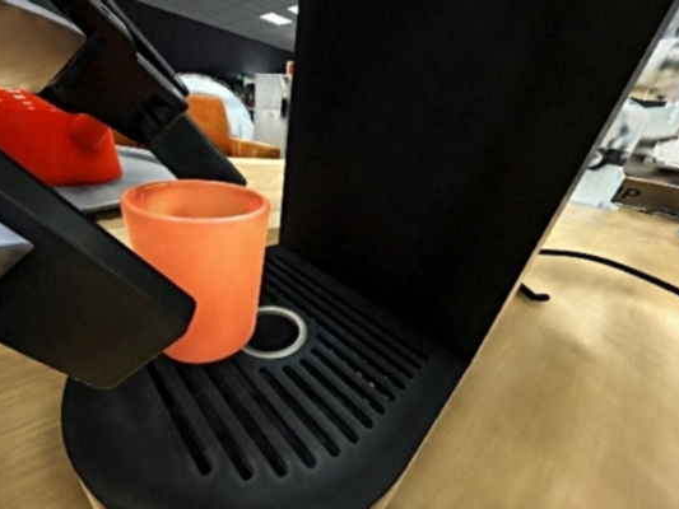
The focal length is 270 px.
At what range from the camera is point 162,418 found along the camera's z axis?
2.64 inches

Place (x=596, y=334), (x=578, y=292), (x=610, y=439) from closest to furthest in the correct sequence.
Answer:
1. (x=610, y=439)
2. (x=596, y=334)
3. (x=578, y=292)

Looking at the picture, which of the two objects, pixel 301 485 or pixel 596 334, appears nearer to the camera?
pixel 301 485

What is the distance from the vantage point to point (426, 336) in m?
0.118

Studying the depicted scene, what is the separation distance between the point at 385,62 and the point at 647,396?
0.696ft

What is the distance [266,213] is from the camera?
0.075 meters

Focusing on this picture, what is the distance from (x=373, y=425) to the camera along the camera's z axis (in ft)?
0.255

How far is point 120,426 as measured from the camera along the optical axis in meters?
0.063

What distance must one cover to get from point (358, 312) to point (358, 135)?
0.077m

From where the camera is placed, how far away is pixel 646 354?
19.1 cm

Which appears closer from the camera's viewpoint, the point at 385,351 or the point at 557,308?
the point at 385,351

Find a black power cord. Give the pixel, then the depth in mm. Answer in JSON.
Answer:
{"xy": [571, 253], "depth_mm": 281}

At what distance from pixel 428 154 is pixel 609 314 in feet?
0.781

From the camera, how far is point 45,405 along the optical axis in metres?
0.089

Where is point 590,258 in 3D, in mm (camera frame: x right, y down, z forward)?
(242, 4, 283)

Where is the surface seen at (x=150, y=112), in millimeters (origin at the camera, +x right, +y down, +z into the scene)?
(-78, -58, 106)

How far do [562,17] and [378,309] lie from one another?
0.108 meters

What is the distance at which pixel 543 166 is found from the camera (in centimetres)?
8.1
